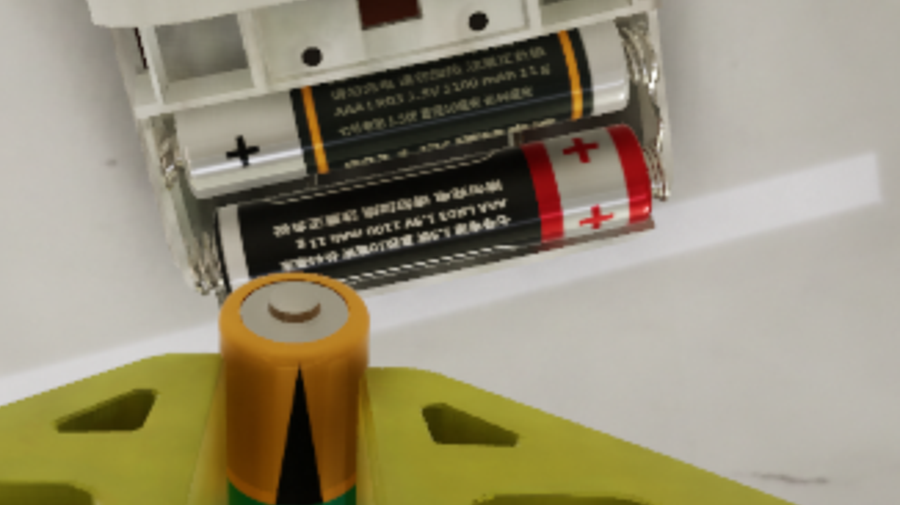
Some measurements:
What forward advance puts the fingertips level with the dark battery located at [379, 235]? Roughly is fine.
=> 3 cm or so.
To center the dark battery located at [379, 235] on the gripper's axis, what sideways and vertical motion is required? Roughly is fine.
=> You'd move 1 cm right and 1 cm down.
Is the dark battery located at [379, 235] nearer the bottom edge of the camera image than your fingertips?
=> No.
